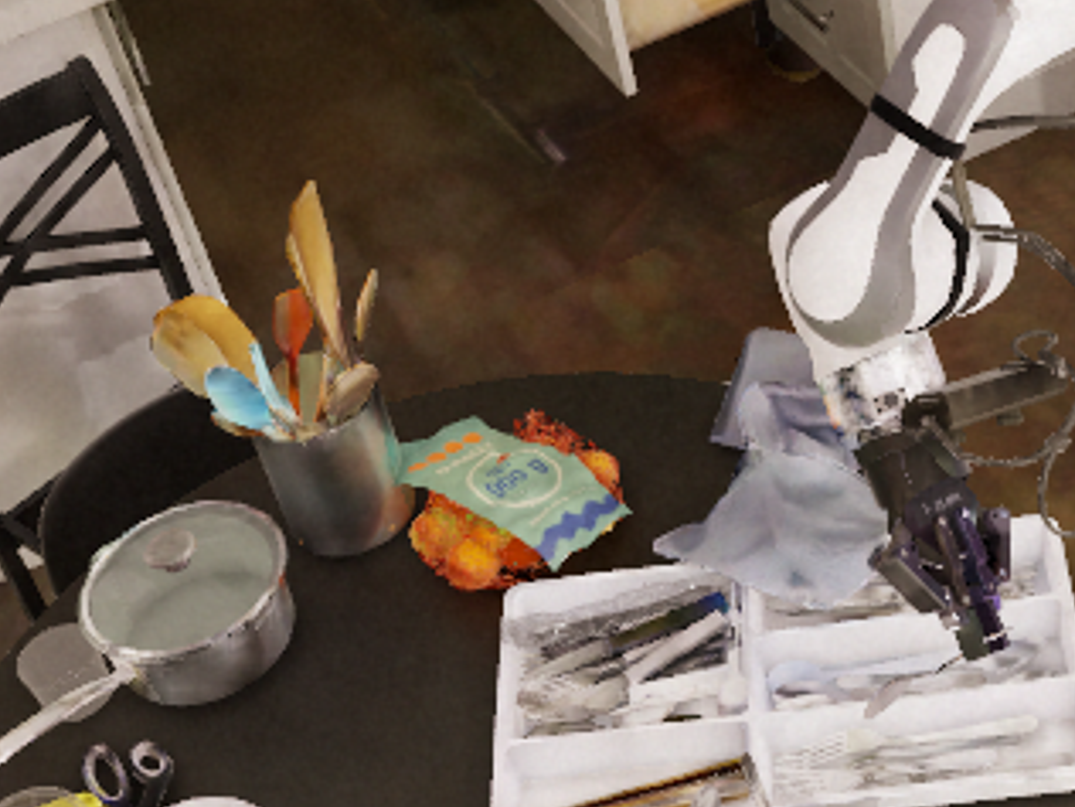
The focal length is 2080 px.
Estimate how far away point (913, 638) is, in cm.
181.2
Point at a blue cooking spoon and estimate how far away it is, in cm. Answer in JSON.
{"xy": [250, 410], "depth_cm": 192.5}
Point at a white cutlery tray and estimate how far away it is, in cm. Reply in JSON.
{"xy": [559, 778], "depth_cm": 180.5}
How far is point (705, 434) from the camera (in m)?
2.087
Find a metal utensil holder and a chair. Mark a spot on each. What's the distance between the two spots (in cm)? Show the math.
Metal utensil holder: at (341, 478), depth ≈ 200.2 cm
Chair: at (144, 440), depth ≈ 270.4 cm
Difference in the image plane ≈ 33.2 cm
Depth difference = 270.4 - 200.2 = 70.2 cm
Distance = sqrt(difference in the image plane^2 + depth difference^2) = sqrt(33.2^2 + 70.2^2) = 77.7 cm
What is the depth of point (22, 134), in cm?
263.9
